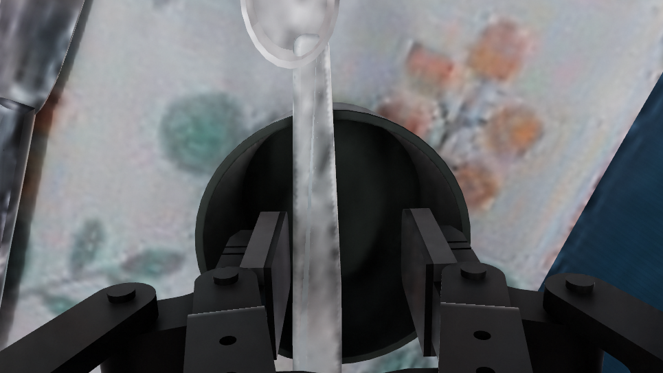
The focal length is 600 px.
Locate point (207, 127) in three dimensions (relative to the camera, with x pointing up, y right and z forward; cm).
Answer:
(2.1, -4.3, 20.9)

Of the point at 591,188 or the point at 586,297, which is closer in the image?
the point at 586,297

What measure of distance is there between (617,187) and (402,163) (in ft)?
0.27

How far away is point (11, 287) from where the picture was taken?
227mm

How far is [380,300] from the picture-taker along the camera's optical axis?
19.8 cm

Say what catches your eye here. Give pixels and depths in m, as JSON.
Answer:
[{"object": "long-handled spoon", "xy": [290, 25], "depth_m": 0.148}]

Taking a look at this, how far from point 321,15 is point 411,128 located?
0.243 ft

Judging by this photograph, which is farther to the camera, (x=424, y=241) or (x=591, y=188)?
(x=591, y=188)

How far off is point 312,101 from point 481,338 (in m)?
0.08

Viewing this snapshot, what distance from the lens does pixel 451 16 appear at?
0.20 meters

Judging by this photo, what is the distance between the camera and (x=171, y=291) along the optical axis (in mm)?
229

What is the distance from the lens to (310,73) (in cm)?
14.8

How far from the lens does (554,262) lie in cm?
22.8

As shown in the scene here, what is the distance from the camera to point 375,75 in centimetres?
20.4

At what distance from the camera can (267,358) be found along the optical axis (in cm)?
8.1

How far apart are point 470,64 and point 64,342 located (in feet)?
0.51

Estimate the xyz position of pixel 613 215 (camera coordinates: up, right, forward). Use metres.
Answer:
(-0.011, 0.105, 0.222)

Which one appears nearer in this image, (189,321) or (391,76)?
(189,321)
